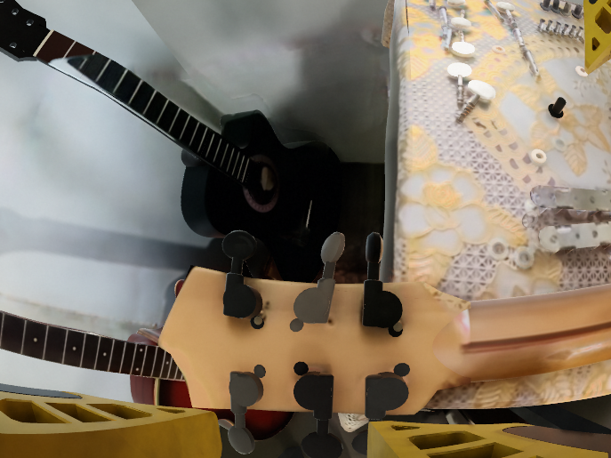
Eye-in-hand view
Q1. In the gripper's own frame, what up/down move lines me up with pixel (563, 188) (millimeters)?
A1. The gripper should go 87 mm up.

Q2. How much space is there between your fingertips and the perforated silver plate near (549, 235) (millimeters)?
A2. I'd put it at 169 mm.

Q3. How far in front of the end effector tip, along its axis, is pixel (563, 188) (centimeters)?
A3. Around 8.7 cm to go.

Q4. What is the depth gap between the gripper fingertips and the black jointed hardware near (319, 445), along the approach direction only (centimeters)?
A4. Roughly 5.6 cm.

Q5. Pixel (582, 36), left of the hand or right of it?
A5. Pixel (582, 36)? right.

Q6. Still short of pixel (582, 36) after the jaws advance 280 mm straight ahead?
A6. nope

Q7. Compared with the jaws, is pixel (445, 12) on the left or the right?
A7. Right, as far as I can tell.

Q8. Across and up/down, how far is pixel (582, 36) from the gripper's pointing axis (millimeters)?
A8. The gripper should go 267 mm right and 268 mm up.

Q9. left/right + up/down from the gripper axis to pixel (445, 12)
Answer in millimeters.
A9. You'd move 111 mm right and 271 mm up.

